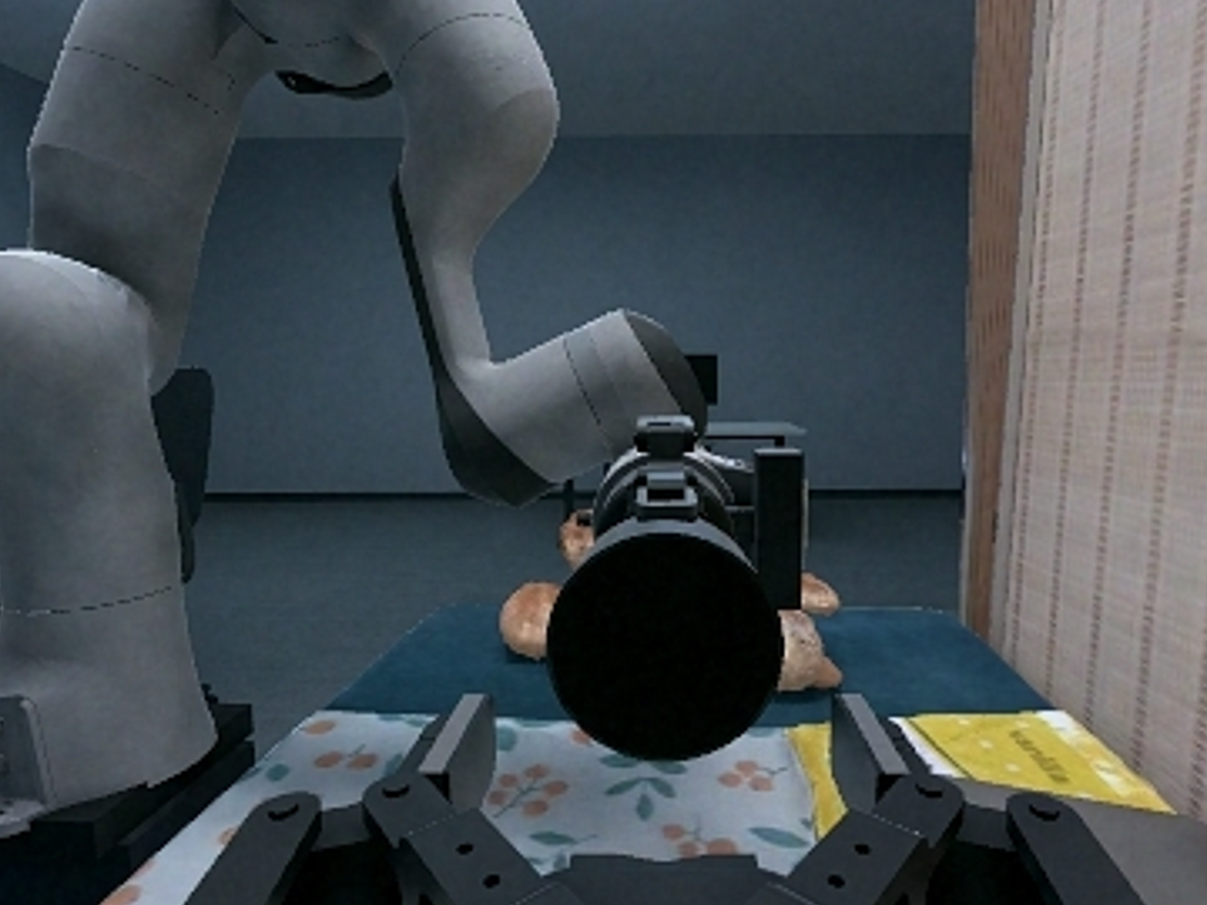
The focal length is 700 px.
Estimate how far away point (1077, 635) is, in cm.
76.9
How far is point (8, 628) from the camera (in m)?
0.49
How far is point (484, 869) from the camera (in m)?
0.10
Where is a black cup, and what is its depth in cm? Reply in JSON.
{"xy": [652, 628], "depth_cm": 29.4}
